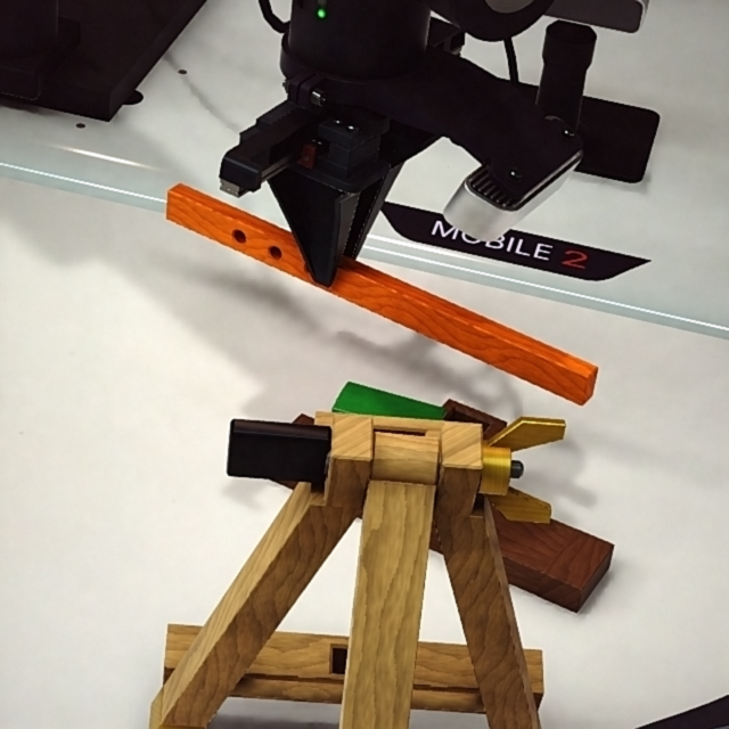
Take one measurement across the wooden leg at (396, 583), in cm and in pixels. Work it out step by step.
True span ~ 2.1 cm
Endpoints: (355, 579), (424, 587)
Span in the image = sqrt((424 - 355)**2 + (587 - 579)**2) = 69 px
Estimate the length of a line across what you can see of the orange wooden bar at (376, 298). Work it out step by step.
True span ~ 1.8 cm
Endpoints: (371, 311), (388, 274)
Span in the image = sqrt((388 - 371)**2 + (311 - 274)**2) = 41 px
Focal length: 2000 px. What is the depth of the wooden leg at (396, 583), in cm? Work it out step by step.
Depth = focal length * true span / span in the image = 2000 * 2.1 / 69 = 60.9 cm
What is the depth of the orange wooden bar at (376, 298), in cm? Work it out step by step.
Depth = focal length * true span / span in the image = 2000 * 1.8 / 41 = 87.8 cm
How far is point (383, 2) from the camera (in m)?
0.79
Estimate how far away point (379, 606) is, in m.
0.59
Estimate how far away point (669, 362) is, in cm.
96.5
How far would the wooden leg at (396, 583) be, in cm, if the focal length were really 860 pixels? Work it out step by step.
Depth = focal length * true span / span in the image = 860 * 2.1 / 69 = 26.2 cm
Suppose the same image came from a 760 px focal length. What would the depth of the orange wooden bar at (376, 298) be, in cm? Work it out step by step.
Depth = focal length * true span / span in the image = 760 * 1.8 / 41 = 33.4 cm
